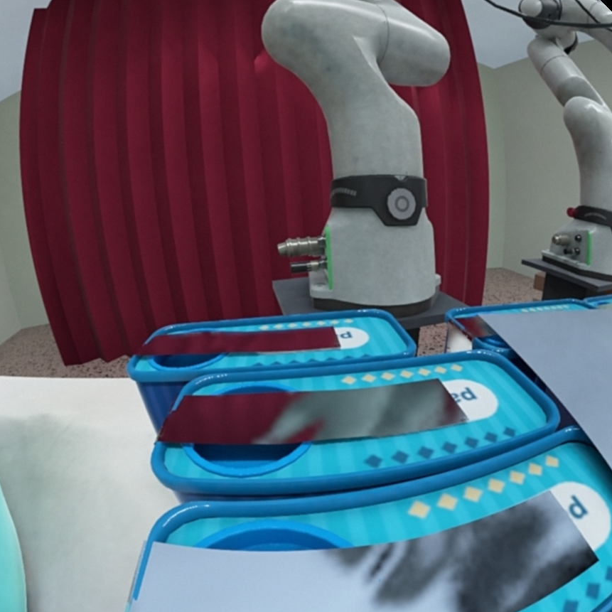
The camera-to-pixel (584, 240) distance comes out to 46.9 centimeters.
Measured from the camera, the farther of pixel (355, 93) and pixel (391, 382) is pixel (355, 93).
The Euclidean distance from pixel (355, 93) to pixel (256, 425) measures 33.0 centimeters.
